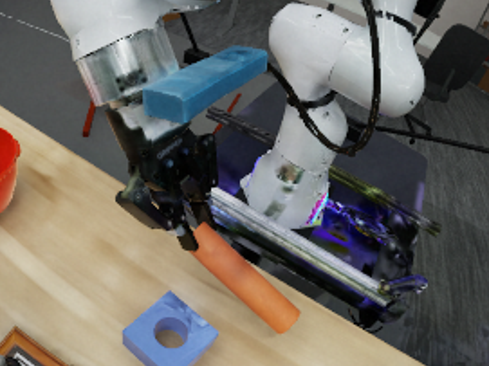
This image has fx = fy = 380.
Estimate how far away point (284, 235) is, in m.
0.690
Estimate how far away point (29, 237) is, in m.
0.463
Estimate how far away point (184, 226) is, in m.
0.389
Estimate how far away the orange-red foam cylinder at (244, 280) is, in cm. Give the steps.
Real size ≈ 14.8 cm
Endpoints: (193, 233), (292, 325)
Apparent size = sqrt((292 - 193)^2 + (325 - 233)^2) = 135 px
Depth = focal length * real size / apparent size = 380 * 14.8 / 135 = 41.7 cm
